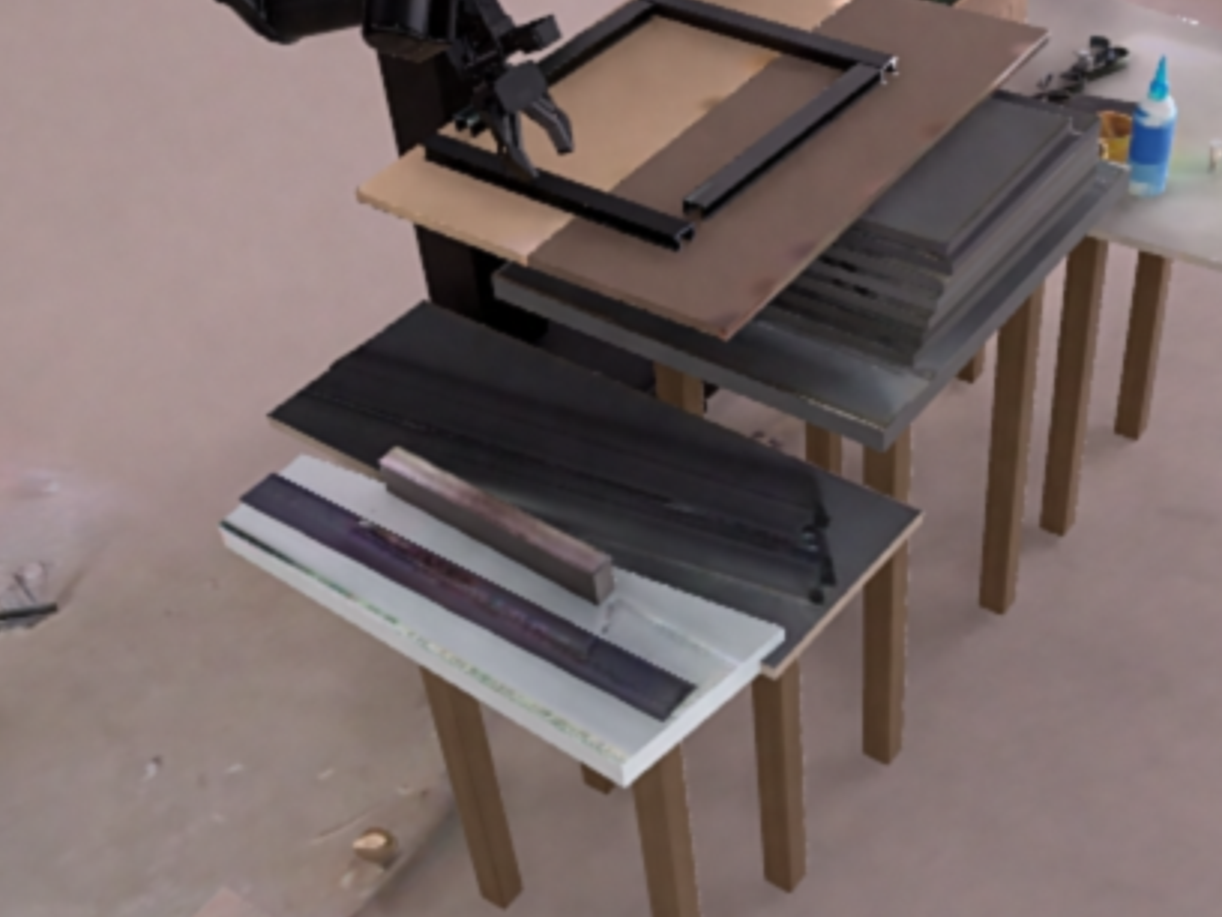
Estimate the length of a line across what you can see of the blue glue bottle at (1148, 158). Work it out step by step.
Actual size ≈ 16.5 cm
Opposite edges: (1143, 197), (1158, 87)
Apparent size = √((1158 − 1143)² + (197 − 87)²) = 111 px
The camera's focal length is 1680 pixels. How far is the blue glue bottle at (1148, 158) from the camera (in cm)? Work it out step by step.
Depth = focal length × actual size / apparent size = 1680 × 16.5 / 111 = 249.7 cm
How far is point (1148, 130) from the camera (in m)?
2.430
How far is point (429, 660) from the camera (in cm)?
189.7
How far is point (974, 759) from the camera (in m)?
2.697
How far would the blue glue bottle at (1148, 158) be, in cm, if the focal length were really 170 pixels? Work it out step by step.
Depth = focal length × actual size / apparent size = 170 × 16.5 / 111 = 25.3 cm
